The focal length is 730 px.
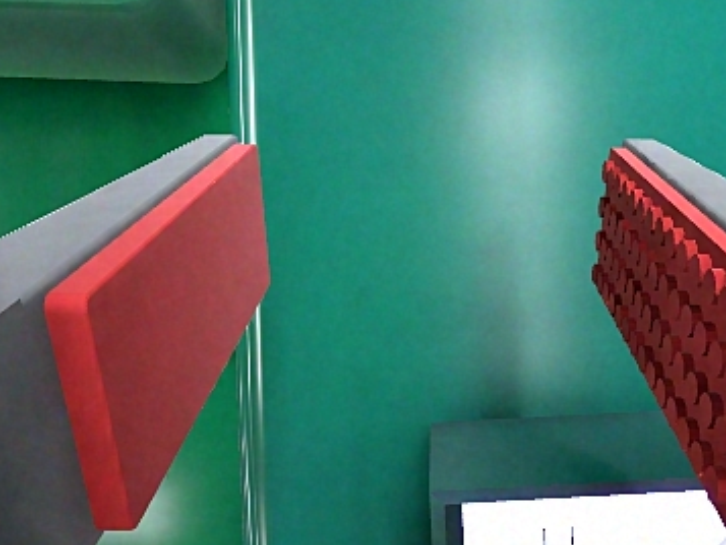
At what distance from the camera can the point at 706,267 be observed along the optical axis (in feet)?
0.205

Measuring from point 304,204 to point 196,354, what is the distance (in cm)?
11.7

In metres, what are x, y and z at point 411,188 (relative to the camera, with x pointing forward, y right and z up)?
(0.190, 0.013, 0.021)

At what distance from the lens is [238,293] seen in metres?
0.095

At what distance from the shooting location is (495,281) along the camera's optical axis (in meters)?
0.186

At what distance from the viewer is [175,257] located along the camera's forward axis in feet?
0.239

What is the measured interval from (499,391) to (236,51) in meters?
0.110

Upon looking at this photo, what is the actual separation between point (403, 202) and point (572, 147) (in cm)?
4.6

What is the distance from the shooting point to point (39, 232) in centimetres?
6.6

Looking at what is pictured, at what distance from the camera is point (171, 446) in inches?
2.79

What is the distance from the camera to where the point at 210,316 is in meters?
0.083

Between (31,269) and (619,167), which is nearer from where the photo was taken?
(31,269)

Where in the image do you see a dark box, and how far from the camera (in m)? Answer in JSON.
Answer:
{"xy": [635, 452], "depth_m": 0.129}

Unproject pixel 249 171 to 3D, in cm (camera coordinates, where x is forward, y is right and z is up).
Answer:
(10.1, -1.5, 1.3)

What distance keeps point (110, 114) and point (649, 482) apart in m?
0.172

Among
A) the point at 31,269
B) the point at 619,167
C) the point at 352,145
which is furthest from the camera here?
the point at 352,145

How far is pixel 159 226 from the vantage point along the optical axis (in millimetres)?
70
